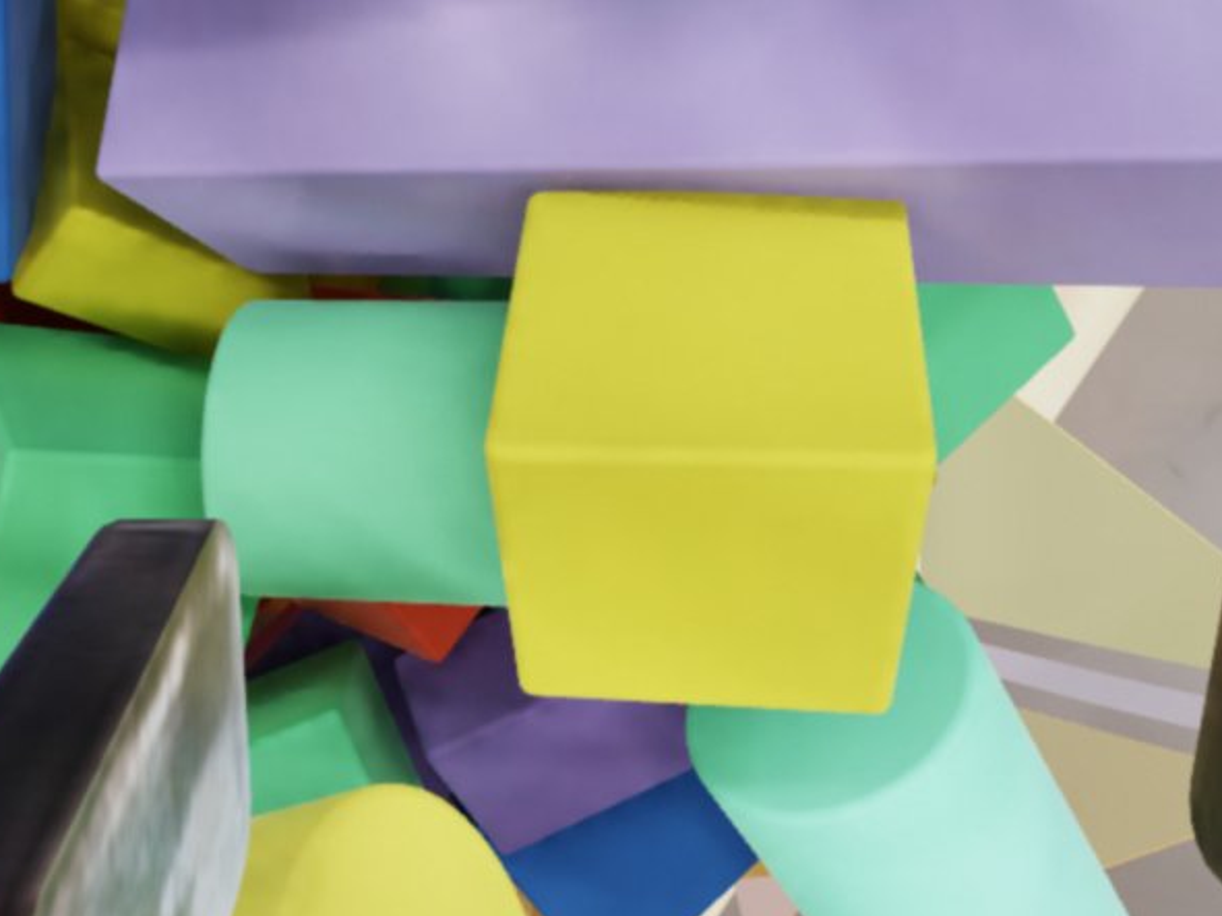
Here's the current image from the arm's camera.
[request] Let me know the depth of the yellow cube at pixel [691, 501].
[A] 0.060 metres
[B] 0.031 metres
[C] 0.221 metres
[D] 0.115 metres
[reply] D
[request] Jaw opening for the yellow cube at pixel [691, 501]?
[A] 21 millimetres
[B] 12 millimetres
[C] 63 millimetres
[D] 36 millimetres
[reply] D
